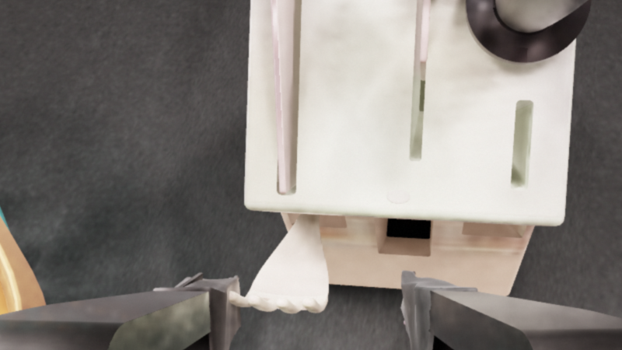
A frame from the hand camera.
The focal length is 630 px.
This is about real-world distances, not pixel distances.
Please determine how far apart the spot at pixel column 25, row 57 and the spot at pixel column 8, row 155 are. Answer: Approximately 5.8 cm.
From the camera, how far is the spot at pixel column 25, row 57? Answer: Approximately 32.0 cm.
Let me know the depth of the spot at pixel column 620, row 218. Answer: Approximately 23.4 cm.
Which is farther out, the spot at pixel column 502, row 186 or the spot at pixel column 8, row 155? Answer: The spot at pixel column 8, row 155.
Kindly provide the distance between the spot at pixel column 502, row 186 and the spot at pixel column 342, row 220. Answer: Approximately 8.0 cm.
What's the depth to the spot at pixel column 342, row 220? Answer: Approximately 20.4 cm.
